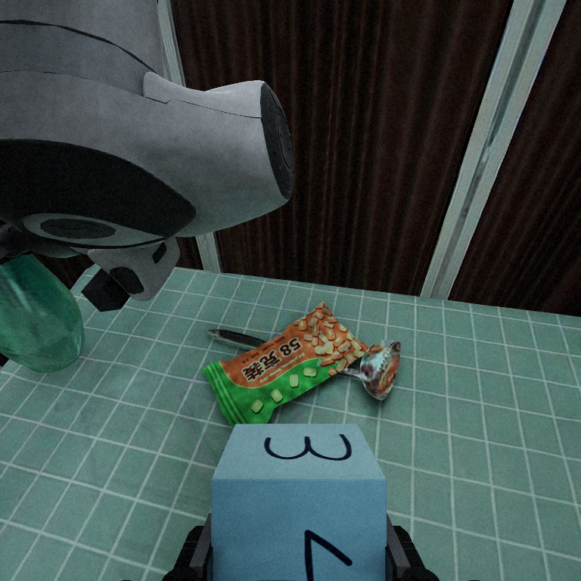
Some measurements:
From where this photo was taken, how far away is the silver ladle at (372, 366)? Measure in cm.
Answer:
41.9 cm
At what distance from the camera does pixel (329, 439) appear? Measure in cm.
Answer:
18.8 cm
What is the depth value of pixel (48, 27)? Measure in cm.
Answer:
14.5 cm
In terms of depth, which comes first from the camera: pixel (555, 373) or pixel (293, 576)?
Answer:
pixel (293, 576)
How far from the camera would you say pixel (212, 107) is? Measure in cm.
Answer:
19.2 cm
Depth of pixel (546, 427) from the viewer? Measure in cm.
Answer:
42.9 cm
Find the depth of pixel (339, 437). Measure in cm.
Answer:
19.1 cm
